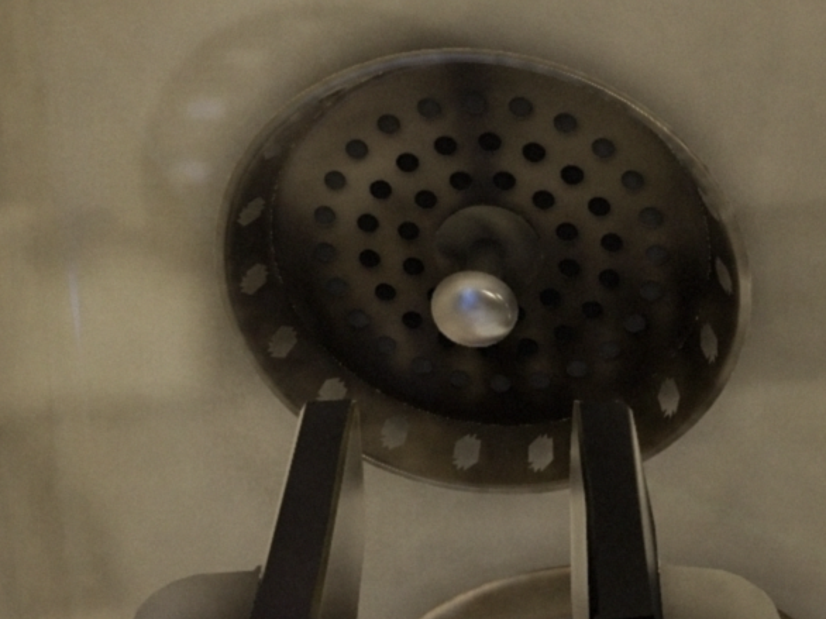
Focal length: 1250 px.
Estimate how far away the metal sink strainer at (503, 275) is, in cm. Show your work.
True span: about 8.2 cm
Opposite edges: (217, 218), (748, 324)
Span in the image = sqrt((748 - 217)^2 + (324 - 218)^2) = 541 px
Depth = focal length * true span / span in the image = 1250 * 8.2 / 541 = 18.9 cm
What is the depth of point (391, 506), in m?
0.25
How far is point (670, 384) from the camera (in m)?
0.23
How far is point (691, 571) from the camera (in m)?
0.13
